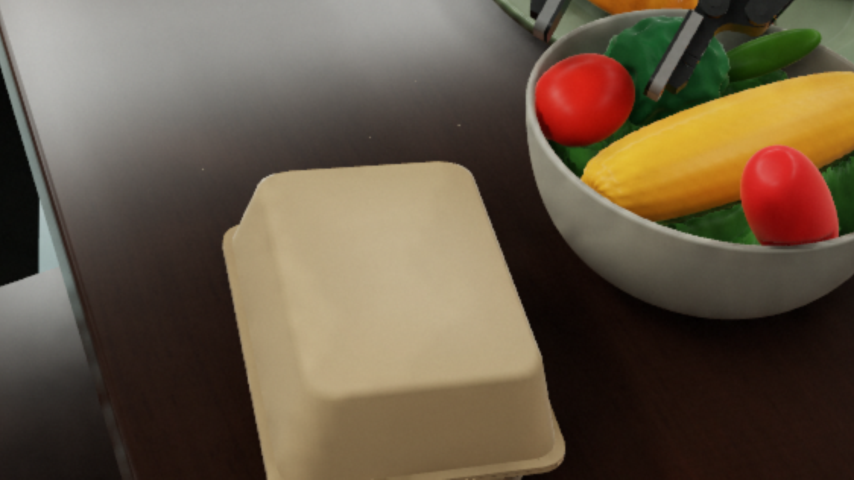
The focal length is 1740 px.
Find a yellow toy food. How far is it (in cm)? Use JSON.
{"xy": [692, 173], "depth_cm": 68.4}
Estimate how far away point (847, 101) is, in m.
0.74
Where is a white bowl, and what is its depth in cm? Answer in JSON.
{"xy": [663, 281], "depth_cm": 68.2}
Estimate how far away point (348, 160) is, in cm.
77.1
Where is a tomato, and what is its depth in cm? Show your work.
Pixel: (597, 93)
Edge pixels: (570, 56), (598, 141)
Span in the image = √((598 - 570)² + (141 - 56)²) = 89 px
True span ≈ 3.8 cm
Depth = focal length × true span / span in the image = 1740 × 3.8 / 89 = 74.3 cm
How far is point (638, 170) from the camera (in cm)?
67.5
